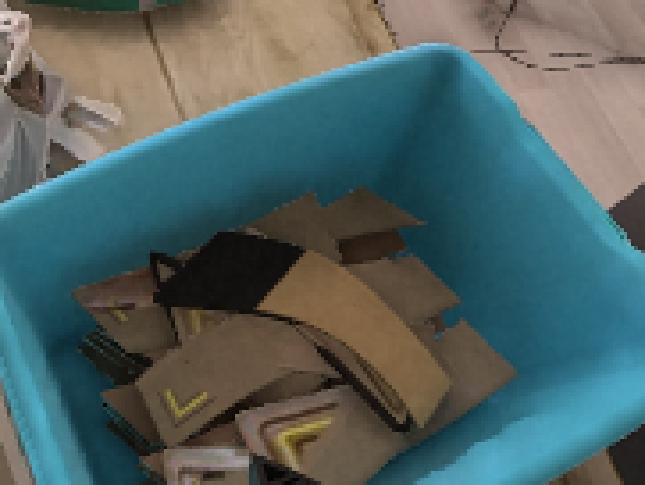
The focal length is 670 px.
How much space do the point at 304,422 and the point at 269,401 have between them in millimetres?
22

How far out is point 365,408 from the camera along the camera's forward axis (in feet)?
1.28

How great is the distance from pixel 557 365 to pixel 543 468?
13.7cm

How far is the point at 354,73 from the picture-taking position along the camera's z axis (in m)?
0.40

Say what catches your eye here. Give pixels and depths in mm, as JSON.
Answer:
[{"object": "strap", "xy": [297, 422], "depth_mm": 377}]

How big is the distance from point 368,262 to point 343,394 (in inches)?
3.39

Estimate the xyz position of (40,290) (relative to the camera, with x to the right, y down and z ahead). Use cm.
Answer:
(-17.3, 3.0, 38.2)

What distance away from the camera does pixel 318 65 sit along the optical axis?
0.62 m

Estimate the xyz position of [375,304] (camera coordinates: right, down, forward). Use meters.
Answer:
(0.024, 0.036, 0.412)

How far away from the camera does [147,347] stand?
37.5cm

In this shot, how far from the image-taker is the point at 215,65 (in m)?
0.60

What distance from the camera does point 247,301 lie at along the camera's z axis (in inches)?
15.49

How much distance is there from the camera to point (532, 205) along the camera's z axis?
1.379 feet

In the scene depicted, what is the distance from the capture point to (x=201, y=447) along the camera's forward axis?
0.36 m
